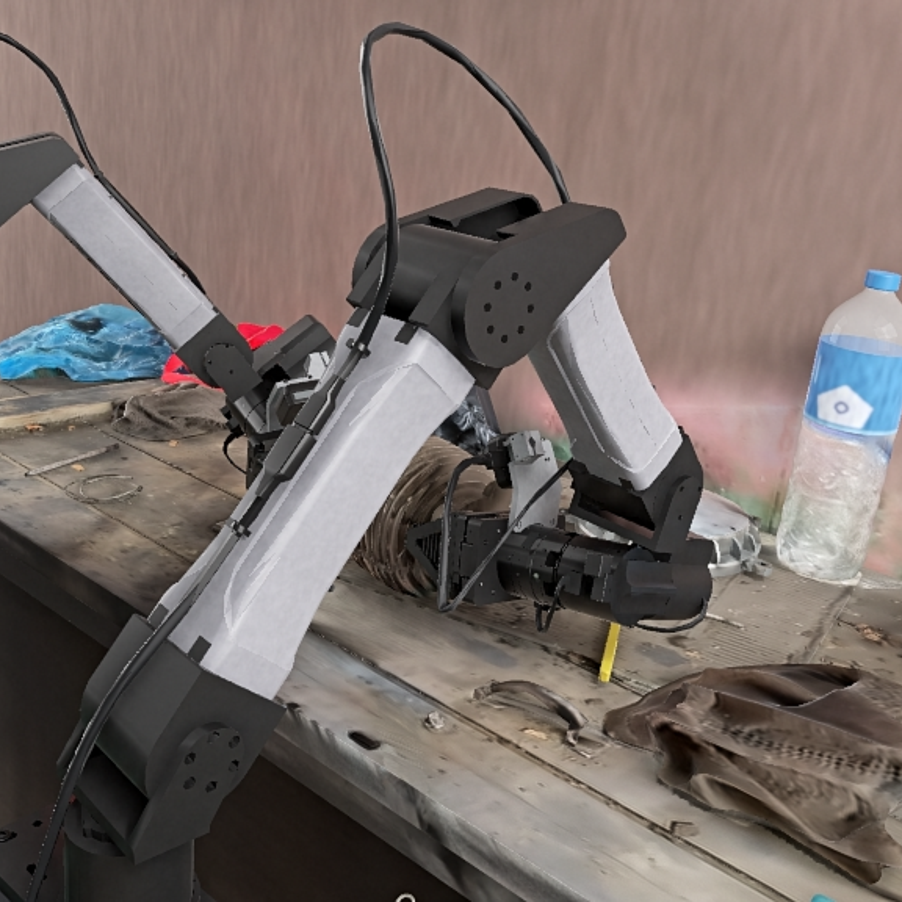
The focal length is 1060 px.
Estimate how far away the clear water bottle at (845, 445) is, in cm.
102.4
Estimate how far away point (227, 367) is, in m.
0.999
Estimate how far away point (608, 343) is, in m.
0.640
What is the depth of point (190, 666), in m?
0.492
